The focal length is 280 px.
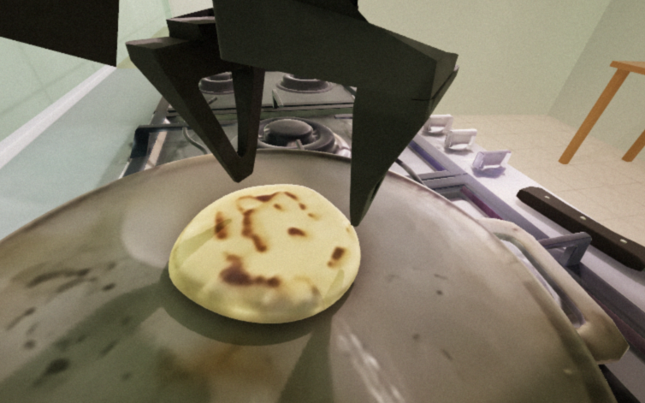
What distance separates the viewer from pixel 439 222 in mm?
205

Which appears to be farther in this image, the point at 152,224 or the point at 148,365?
the point at 152,224

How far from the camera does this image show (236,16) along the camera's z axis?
0.268 ft

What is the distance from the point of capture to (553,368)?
0.420ft

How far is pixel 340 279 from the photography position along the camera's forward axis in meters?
0.144

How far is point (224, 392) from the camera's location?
113mm

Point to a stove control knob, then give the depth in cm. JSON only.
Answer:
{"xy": [488, 159], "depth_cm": 34.1}

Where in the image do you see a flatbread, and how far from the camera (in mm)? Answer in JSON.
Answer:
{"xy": [219, 253], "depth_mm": 148}

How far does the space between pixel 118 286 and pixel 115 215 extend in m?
0.065

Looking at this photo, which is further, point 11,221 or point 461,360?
point 11,221

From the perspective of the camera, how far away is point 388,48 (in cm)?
6.9

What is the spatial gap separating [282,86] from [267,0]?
0.561 m

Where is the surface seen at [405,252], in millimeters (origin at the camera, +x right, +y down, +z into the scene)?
(53, 33, 179)

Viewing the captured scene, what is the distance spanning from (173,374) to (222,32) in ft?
0.434

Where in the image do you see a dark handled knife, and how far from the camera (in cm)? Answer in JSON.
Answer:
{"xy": [562, 213], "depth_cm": 26.6}

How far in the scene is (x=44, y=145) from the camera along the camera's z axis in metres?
0.343

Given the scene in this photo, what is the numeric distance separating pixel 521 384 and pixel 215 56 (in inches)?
7.76

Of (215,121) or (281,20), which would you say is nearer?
(281,20)

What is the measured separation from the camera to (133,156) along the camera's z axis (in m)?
0.321

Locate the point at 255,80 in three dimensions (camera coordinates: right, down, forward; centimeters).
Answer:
(-3.6, -6.5, 15.0)
